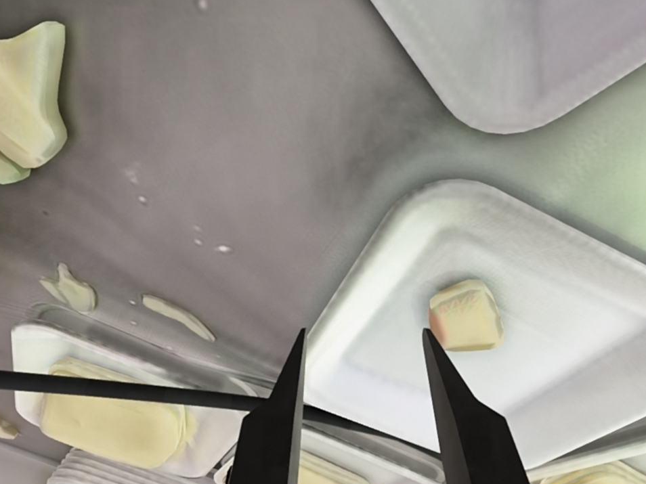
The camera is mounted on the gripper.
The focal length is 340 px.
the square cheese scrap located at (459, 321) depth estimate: 0.146 meters
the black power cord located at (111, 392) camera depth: 0.182 meters
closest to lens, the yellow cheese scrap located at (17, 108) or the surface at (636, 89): the surface at (636, 89)
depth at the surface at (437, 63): 0.082 meters
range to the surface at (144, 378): 0.235 meters
